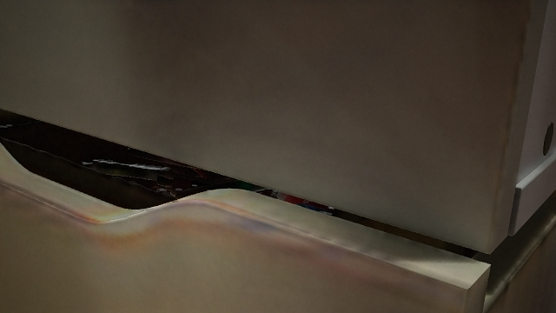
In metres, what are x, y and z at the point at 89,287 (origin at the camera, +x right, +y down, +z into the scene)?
(-0.067, 0.047, 0.198)

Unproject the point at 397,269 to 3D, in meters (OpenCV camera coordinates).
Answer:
(0.026, 0.025, 0.121)

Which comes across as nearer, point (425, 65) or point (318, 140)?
point (425, 65)

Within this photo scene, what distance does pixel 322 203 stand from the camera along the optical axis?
148mm

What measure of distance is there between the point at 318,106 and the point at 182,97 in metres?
0.050

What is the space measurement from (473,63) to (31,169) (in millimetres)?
250

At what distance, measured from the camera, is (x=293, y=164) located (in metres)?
0.152

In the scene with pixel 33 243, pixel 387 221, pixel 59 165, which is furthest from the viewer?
pixel 59 165

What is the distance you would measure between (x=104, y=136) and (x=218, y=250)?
0.073 metres

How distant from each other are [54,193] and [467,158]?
0.159m

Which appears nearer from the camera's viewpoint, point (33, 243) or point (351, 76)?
point (351, 76)

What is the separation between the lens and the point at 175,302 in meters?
0.170

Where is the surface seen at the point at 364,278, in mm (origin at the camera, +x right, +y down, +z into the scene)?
(20, 28, 127)

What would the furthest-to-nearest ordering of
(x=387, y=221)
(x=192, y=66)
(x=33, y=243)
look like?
(x=33, y=243)
(x=192, y=66)
(x=387, y=221)

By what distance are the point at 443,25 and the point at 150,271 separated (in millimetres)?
114

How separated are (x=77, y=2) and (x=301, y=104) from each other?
9.9 cm

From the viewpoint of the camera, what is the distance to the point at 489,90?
0.383 ft

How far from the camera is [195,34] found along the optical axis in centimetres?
16.4

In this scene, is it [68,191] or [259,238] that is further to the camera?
[68,191]

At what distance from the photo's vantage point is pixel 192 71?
168 millimetres

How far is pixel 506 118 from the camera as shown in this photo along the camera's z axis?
0.116 meters

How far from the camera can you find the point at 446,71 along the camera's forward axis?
0.121m

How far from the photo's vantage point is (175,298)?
6.68 inches
